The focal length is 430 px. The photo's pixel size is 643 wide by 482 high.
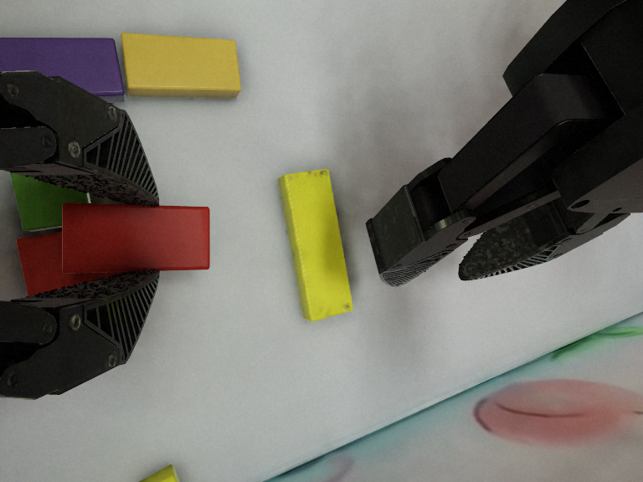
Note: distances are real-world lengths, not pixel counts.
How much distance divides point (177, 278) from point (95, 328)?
11.1 centimetres

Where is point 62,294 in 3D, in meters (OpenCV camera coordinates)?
(-0.090, 0.019, 0.148)

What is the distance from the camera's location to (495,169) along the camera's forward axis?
0.14 m

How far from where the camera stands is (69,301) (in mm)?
132

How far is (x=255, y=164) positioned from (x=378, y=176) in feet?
0.29

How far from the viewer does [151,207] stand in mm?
191

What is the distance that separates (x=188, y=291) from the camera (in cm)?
24.8

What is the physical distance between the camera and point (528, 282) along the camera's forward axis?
0.35m

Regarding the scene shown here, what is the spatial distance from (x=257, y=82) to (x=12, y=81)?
0.580 ft

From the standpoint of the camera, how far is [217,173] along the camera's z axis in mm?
255

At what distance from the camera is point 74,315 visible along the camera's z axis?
0.12 m

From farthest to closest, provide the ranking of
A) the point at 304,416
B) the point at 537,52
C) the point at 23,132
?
the point at 304,416 → the point at 537,52 → the point at 23,132

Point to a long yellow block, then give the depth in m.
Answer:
(311, 189), 0.262 m

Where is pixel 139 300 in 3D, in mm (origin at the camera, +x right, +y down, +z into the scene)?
(-71, 23, 167)

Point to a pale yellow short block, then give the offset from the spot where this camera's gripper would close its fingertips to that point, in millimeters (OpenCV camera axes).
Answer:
(166,69), offset (-3, -91, 32)

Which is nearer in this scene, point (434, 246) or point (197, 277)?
point (434, 246)

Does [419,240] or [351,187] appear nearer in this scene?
[419,240]

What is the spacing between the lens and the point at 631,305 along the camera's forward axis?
0.40 metres

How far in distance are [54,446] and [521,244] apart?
0.878ft
